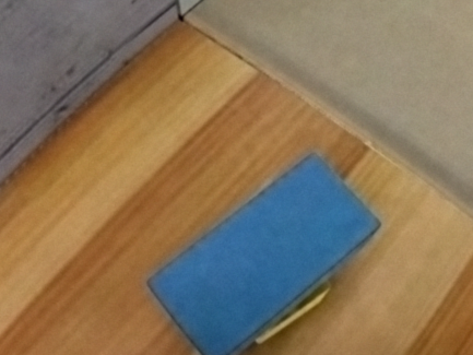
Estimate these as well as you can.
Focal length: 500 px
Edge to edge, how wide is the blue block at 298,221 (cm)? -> 2.9
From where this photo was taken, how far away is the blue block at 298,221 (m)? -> 0.130
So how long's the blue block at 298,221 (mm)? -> 57
